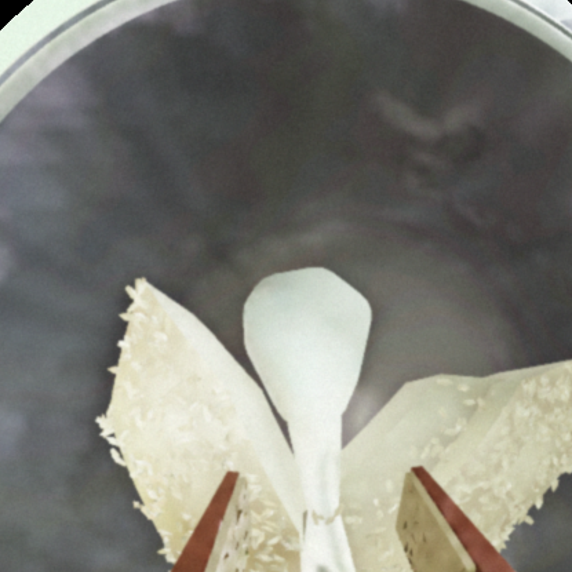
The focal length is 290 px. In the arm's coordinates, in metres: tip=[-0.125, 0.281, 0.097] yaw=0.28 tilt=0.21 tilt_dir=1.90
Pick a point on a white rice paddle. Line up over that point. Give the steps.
White rice paddle: pixel (290, 320)
Going straight down, the gripper lands at: (318, 460)
Offset right in the image ≈ -0.013 m
Offset up in the image ≈ 0.064 m
Image right, in the arm's axes = (cos(yaw), sin(yaw)) = (cos(0.28), sin(0.28)) = (0.961, 0.276)
Image up, in the arm's axes = (-sin(yaw), cos(yaw)) = (-0.276, 0.961)
Move = offset right × image right + offset up × image up = -0.013 × (0.961, 0.276) + 0.064 × (-0.276, 0.961) = (-0.030, 0.058) m
Target = tip + move = (-0.125, 0.281) + (-0.030, 0.058) = (-0.155, 0.339) m
Distance to move = √((-0.030)² + 0.058²) = 0.065 m
Lined up before moving (within 0.02 m)? 0.065 ≥ 0.02, so no
